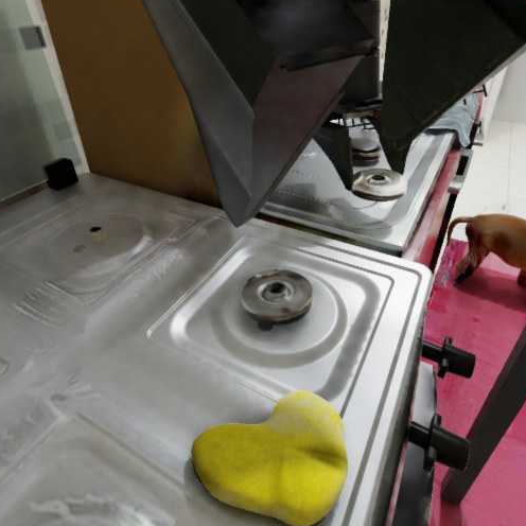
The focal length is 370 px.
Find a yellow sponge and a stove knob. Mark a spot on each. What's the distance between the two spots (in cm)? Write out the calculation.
Yellow sponge: pixel (299, 441), depth ~ 23.7 cm
Stove knob: pixel (433, 444), depth ~ 27.7 cm
Offset in the image plane ~ 10.7 cm
Depth offset = 27.7 - 23.7 = 4.0 cm
Total distance = sqrt(offset in the image plane**2 + depth offset**2) = sqrt(10.7**2 + 4.0**2) = 11.4 cm
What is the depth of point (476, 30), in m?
0.13
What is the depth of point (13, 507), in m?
0.23
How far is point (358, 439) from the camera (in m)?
0.25
